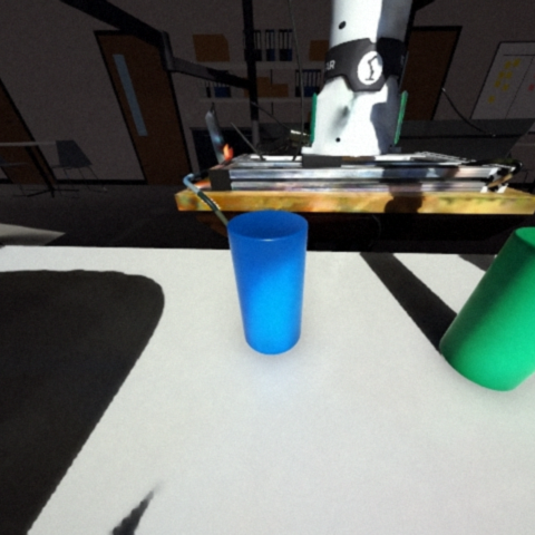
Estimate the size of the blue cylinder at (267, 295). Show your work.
Actual size ≈ 6.3 cm
Edges: (267, 210), (267, 354)
Size in the image = 354 - 210 = 144 px
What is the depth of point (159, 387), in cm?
8.6
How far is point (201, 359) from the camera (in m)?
0.097
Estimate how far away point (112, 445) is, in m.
0.070
